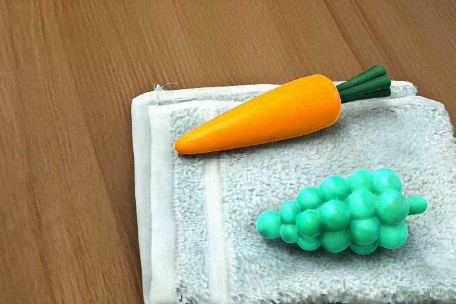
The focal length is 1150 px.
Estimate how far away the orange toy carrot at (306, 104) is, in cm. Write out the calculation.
Actual size ≈ 12.8 cm
Edges: (175, 149), (389, 77)
Size in pixels = √((389 − 175)² + (149 − 77)²) = 226 px
Depth = focal length × actual size ÷ size in pixels = 1150 × 12.8 ÷ 226 = 65.1 cm
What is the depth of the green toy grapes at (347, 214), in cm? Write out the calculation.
Actual size ≈ 8.5 cm
Edges: (258, 233), (424, 199)
Size in pixels = √((424 − 258)² + (233 − 199)²) = 169 px
Depth = focal length × actual size ÷ size in pixels = 1150 × 8.5 ÷ 169 = 57.8 cm
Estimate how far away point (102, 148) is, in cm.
64.2
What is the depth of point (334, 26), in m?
0.753
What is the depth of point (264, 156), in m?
0.622
